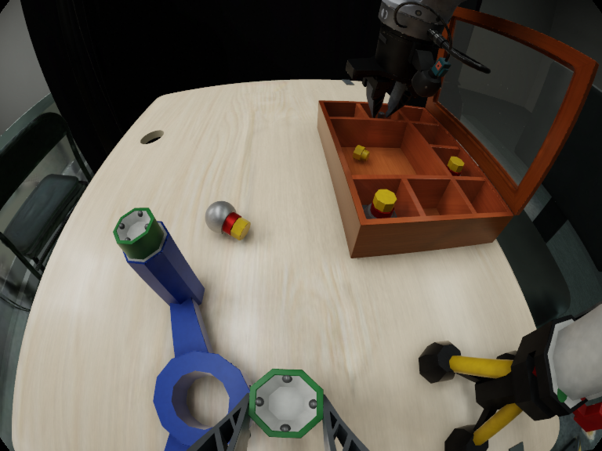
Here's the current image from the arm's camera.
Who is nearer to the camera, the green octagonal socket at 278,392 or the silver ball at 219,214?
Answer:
The green octagonal socket.
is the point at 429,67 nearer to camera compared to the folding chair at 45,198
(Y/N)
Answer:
Y.
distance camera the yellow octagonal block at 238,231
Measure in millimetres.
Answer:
241mm.
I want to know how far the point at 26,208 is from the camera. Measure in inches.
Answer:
23.2in.
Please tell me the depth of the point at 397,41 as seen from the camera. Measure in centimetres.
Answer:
21.4cm.
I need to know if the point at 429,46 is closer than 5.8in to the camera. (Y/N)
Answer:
N.
